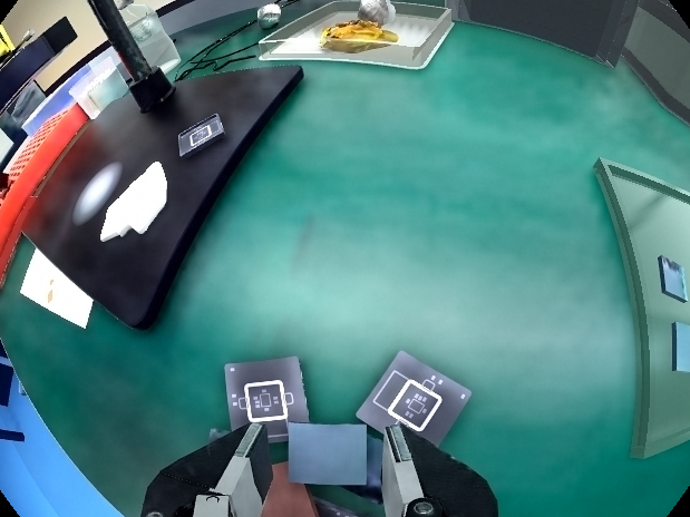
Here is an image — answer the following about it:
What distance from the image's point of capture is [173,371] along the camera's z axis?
0.434 feet

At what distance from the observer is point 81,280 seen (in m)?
0.154

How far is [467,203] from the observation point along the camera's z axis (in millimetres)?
156

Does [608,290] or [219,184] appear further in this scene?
[219,184]

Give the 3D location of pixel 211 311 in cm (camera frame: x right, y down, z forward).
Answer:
(-7.5, 3.0, 14.6)

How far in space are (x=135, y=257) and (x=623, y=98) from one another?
54.9 centimetres

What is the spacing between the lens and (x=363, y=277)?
0.473 feet

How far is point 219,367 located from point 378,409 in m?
0.083

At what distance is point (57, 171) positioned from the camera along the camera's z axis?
0.259 meters

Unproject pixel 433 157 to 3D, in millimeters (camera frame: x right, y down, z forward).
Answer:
(58, -67, 175)

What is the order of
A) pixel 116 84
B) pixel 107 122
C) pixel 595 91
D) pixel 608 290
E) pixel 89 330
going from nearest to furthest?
pixel 608 290, pixel 89 330, pixel 595 91, pixel 107 122, pixel 116 84

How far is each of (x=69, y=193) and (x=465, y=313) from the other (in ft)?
1.314

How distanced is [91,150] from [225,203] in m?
0.274

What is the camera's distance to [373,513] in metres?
0.092

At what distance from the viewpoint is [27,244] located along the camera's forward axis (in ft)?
0.729

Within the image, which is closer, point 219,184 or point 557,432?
point 557,432

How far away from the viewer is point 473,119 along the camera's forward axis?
19.0 cm

